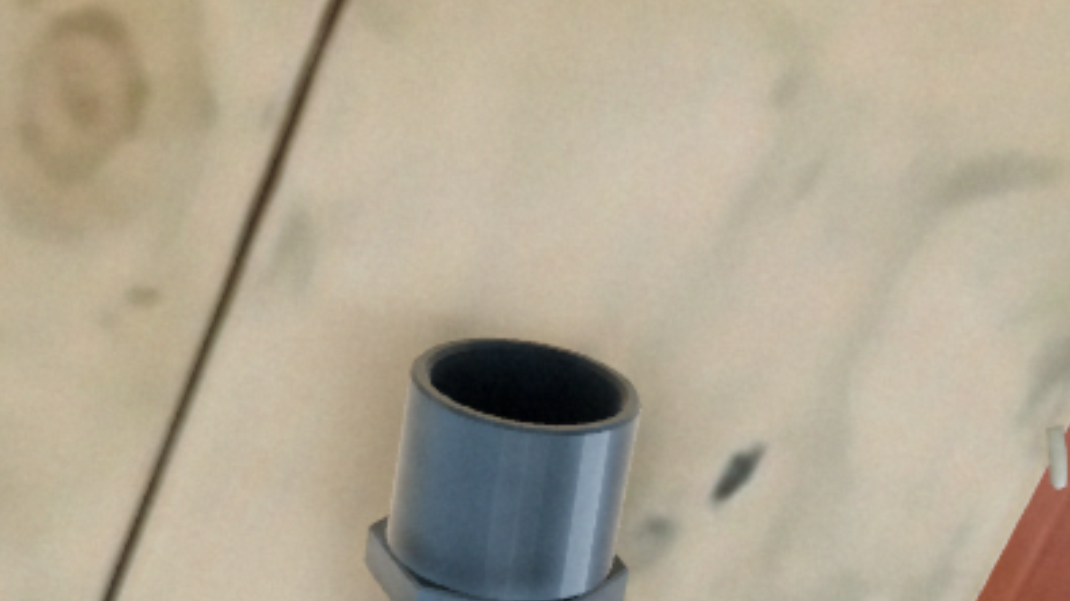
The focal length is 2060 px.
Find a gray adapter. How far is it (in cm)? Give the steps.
Position in the image: (532, 418)
Edge pixels: (368, 531), (625, 567)
Size in pixels = √((625 − 368)² + (567 − 531)²) = 260 px
Real size ≈ 2.9 cm
Depth = focal length × real size / size in pixels = 2060 × 2.9 / 260 = 23.0 cm
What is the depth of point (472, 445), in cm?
21.5
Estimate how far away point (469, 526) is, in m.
0.218
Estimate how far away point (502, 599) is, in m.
0.220
